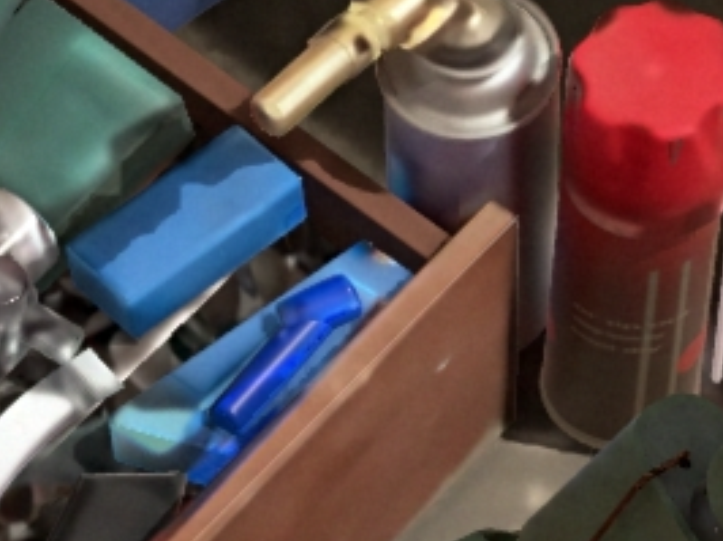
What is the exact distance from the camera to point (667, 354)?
8.489 feet

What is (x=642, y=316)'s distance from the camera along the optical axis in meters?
2.562

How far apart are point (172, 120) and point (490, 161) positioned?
13.2 cm

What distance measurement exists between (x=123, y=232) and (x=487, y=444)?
0.191 meters

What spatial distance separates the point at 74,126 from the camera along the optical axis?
2574mm

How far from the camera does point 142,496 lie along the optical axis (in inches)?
98.02

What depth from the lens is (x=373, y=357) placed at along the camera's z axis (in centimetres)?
248.8

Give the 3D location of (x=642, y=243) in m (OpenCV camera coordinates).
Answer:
(0.107, -0.010, 2.523)

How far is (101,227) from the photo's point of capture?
254.1cm

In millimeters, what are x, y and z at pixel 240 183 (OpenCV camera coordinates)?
(-46, -33, 2550)

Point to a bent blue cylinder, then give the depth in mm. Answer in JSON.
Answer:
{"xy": [235, 414], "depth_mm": 2504}

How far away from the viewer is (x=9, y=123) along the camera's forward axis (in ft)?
8.449

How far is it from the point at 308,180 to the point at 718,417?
1.083ft

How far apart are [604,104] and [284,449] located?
0.576ft

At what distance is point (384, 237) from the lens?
255.2 centimetres
